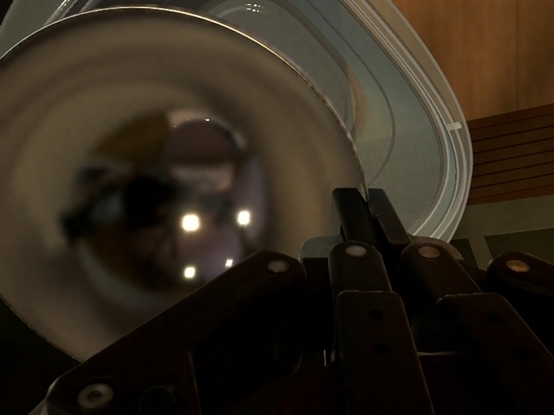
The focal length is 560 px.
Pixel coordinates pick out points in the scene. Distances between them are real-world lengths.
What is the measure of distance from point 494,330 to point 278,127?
120mm

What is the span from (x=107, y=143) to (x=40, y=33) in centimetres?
6.6

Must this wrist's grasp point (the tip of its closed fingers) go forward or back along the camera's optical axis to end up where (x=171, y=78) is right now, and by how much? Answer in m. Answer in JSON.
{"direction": "forward", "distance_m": 0.023}

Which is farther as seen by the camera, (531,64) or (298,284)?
(531,64)

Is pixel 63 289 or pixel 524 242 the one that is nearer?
pixel 63 289

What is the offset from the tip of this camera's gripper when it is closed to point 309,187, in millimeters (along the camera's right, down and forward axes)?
(-13, -10, 27)

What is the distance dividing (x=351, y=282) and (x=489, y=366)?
1.29 inches

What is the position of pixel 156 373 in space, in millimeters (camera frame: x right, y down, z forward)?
(-19, 26, 88)

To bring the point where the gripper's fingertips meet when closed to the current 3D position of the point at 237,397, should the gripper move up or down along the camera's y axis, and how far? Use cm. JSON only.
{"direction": "down", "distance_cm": 3.6}

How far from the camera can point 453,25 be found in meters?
0.94

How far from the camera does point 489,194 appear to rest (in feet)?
3.48

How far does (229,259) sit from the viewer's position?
8.60 inches

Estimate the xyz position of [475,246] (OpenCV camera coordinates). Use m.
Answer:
(0.347, 0.069, 0.982)

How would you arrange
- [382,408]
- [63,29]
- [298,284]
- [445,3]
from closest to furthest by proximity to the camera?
[382,408]
[298,284]
[63,29]
[445,3]

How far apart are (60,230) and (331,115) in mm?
108

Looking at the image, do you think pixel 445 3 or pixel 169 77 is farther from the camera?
pixel 445 3

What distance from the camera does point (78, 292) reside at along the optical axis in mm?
202

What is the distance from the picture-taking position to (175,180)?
220mm

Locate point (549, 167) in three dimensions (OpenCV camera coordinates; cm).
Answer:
(50.0, -7.4, 102.8)

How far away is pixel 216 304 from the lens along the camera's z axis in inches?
4.18

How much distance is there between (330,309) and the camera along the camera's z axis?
0.12 meters

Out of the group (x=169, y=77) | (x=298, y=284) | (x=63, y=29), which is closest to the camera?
(x=298, y=284)

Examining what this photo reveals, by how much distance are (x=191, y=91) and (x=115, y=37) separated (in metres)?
0.04

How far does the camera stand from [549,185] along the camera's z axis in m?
1.04

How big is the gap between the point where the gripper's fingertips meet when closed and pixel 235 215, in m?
0.06

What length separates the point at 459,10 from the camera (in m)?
0.93

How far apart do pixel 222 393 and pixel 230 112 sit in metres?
0.12
